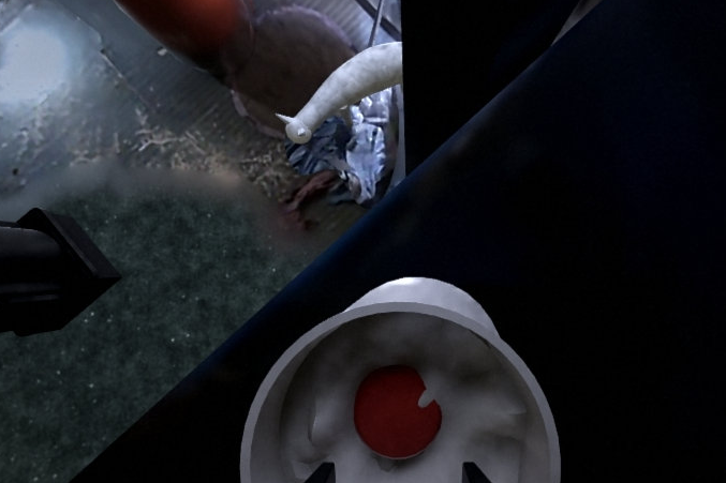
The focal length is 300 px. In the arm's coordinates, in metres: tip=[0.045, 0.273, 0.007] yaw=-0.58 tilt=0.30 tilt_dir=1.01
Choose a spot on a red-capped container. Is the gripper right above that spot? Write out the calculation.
Red-capped container: at (386, 432)
Spot straight below the gripper: (400, 434)
Gap right in the picture ~ -0.006 m
Gap up in the picture ~ 0.001 m
Picture right, in the arm's axes = (cos(yaw), sin(yaw)) = (cos(-0.58), sin(-0.58)) = (0.836, -0.548)
Picture up, in the arm's axes = (-sin(yaw), cos(yaw)) = (0.548, 0.836)
Move = gap right * picture right + gap up * picture up = -0.006 * (0.836, -0.548) + 0.001 * (0.548, 0.836) = (-0.004, 0.004) m
New position = tip + move = (0.045, 0.273) + (-0.004, 0.004) = (0.041, 0.277) m
Length of the move = sqrt((-0.004)**2 + 0.004**2) = 0.006 m
Lined up (within 0.02 m)? 0.006 < 0.02, so yes
